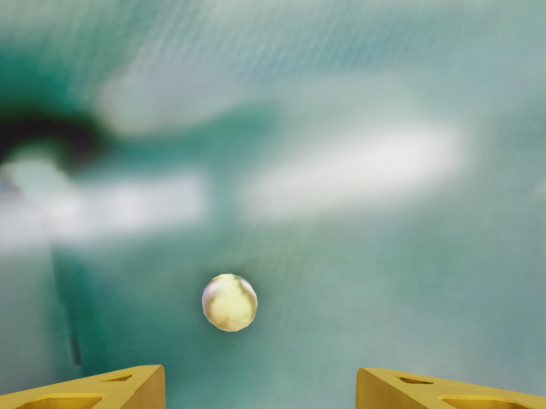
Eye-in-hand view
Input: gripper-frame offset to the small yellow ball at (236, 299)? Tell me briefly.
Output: You'd move 0.5 centimeters to the left, 1.0 centimeters up and 3.4 centimeters forward.
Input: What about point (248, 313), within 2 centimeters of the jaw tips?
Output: No
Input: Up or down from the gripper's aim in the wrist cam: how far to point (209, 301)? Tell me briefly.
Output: It's 0.9 centimeters up.
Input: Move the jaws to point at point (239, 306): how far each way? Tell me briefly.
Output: 0.4 centimeters to the left and 0.8 centimeters up, roughly.
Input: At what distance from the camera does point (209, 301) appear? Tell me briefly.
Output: The camera is 10.2 centimeters from point (209, 301).
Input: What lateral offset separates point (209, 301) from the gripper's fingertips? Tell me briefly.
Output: 1.5 centimeters to the left, more or less.
